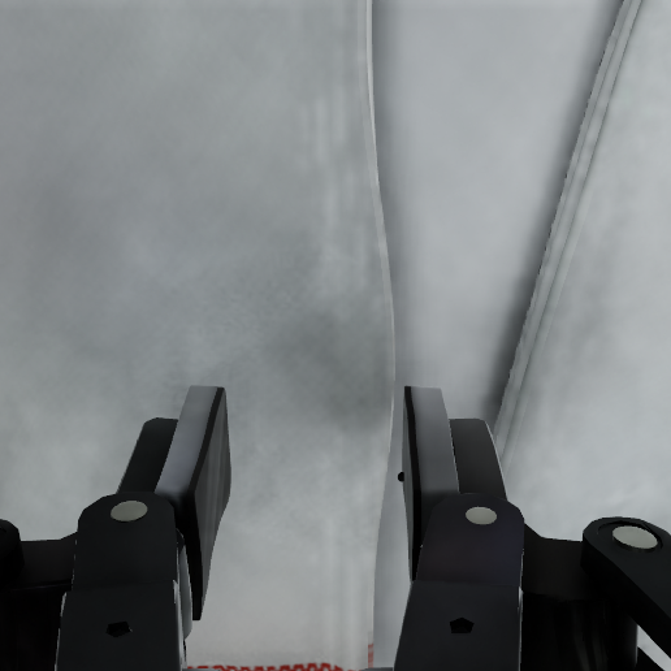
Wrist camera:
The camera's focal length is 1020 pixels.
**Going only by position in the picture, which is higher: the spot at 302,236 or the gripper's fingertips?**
The spot at 302,236

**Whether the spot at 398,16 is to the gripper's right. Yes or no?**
Yes

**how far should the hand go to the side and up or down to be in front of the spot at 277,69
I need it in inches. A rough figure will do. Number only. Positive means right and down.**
(0, -2)

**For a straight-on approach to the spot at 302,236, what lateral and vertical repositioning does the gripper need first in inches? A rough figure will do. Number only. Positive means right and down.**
(0, -1)

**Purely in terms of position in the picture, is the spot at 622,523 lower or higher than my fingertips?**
Lower

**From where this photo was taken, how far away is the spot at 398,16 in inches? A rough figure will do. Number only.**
6

